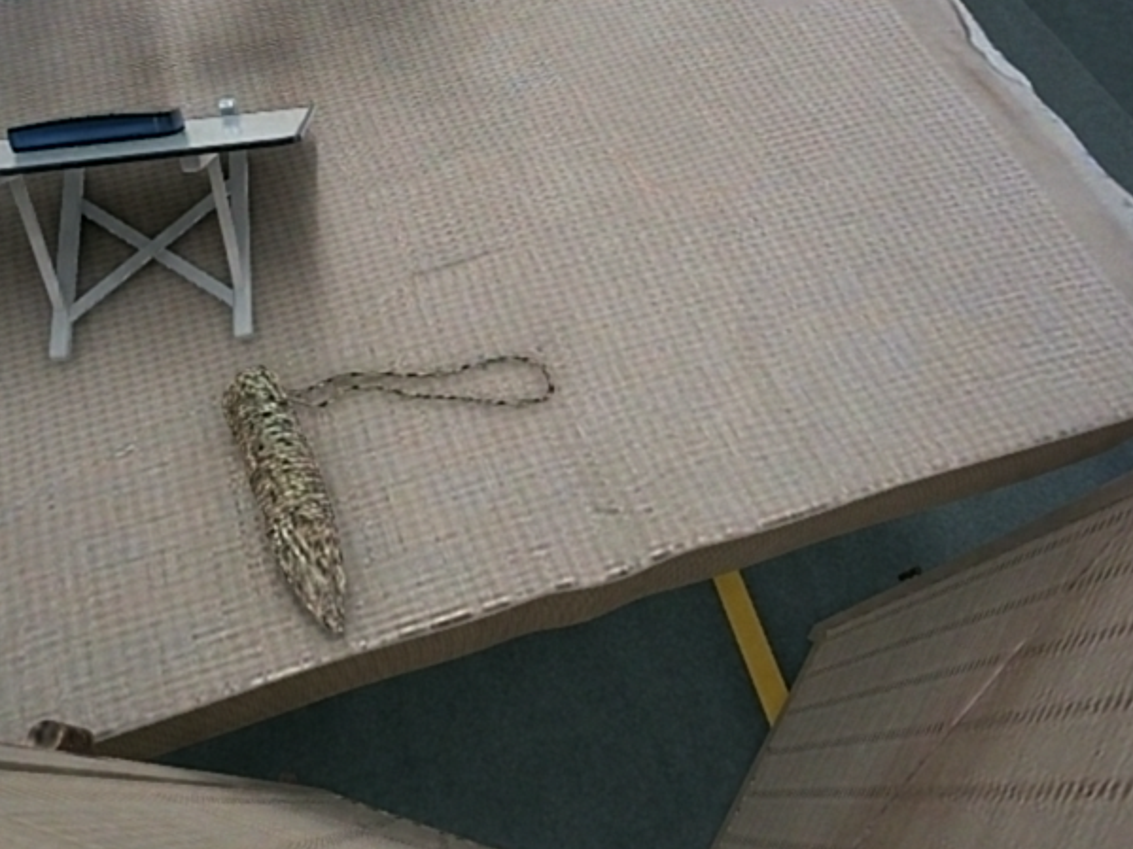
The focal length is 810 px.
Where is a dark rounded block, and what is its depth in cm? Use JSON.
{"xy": [82, 125], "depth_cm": 54.9}
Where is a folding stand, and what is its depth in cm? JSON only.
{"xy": [239, 184], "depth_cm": 68.5}
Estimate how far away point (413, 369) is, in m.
0.622
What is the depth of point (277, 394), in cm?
56.8
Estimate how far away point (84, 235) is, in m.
0.674
